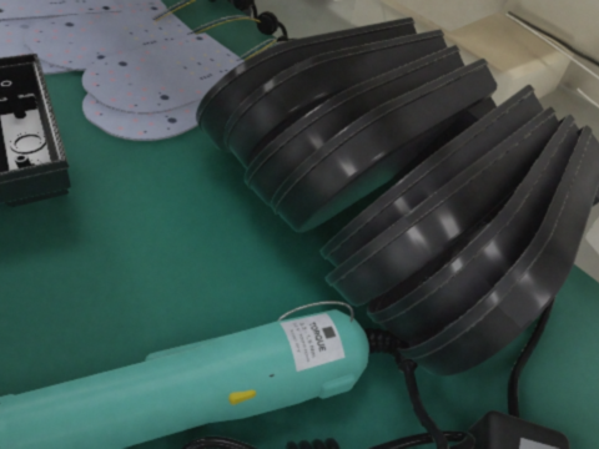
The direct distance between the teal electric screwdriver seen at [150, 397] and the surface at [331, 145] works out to 15 centimetres.
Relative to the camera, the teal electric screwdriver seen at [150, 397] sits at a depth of 21 centimetres.
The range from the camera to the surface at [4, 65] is 33 centimetres.
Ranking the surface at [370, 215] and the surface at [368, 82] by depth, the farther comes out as the surface at [368, 82].
